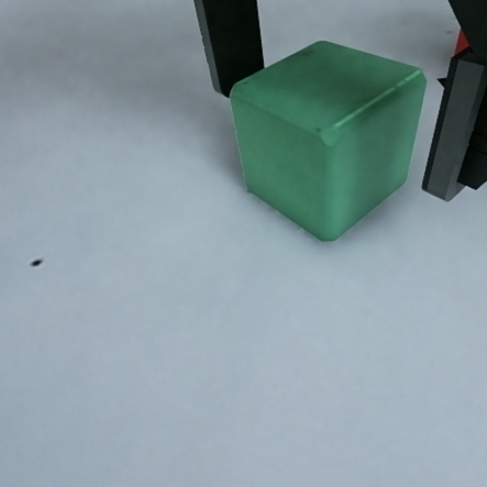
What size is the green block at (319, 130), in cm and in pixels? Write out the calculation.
Real span ≈ 6.6 cm
Opposite edges: (293, 223), (344, 46)
Span in pixels = √((344 − 293)² + (223 − 46)²) = 184 px
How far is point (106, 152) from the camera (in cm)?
20.1
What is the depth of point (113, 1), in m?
0.393
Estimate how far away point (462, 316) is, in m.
0.116
